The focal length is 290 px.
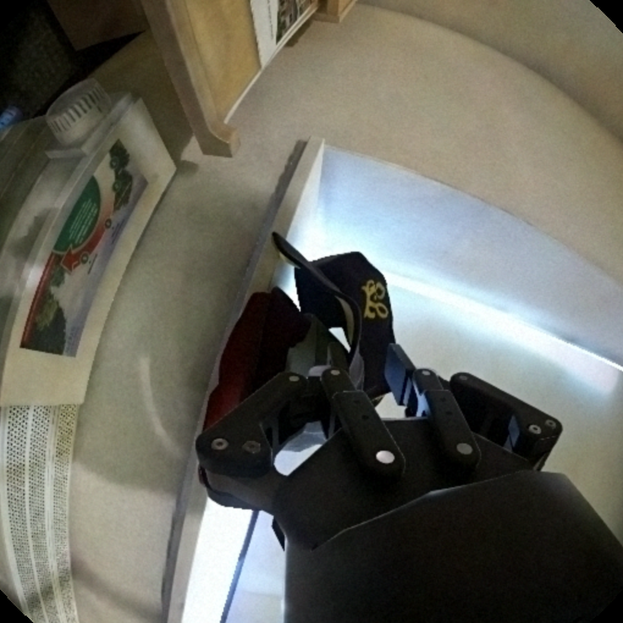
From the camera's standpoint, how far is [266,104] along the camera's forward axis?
352mm

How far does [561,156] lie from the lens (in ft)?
1.25

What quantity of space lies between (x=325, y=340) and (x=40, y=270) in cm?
25.3

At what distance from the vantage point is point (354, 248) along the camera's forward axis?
57.9 centimetres

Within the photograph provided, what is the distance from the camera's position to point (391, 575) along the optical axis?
2.6 cm

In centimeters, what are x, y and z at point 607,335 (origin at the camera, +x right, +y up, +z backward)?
(83.4, -6.7, -50.0)

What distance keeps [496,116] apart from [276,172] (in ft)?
1.51

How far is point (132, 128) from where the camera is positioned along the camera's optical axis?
0.20 m

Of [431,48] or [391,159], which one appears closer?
[391,159]

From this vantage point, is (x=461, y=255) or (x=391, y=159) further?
(x=461, y=255)

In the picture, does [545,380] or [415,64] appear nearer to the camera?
[415,64]

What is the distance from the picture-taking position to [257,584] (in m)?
0.46

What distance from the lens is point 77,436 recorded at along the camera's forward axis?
234mm

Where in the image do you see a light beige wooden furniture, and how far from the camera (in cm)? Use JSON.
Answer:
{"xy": [194, 40], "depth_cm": 12.2}

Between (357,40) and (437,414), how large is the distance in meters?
0.72

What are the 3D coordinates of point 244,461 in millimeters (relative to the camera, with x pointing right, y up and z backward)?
(-18, -41, -71)

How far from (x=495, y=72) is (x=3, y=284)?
0.99m

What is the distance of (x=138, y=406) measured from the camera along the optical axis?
249mm
